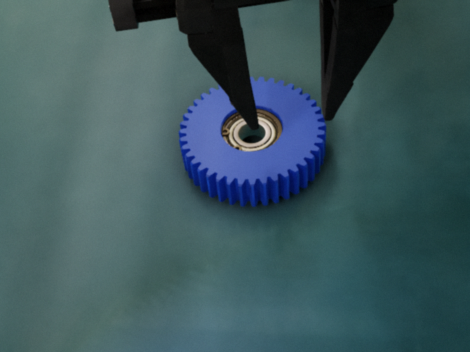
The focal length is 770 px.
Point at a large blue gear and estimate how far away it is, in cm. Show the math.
Location: (299, 138)
Opposite edges: (182, 157), (326, 126)
Apparent span = √((326 − 182)² + (157 − 126)²) = 147 px
Physical span ≈ 8.3 cm
Depth = focal length × physical span / apparent span = 770 × 8.3 / 147 = 43.5 cm
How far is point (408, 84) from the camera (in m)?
0.473
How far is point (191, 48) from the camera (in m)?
0.337
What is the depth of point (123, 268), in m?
0.414
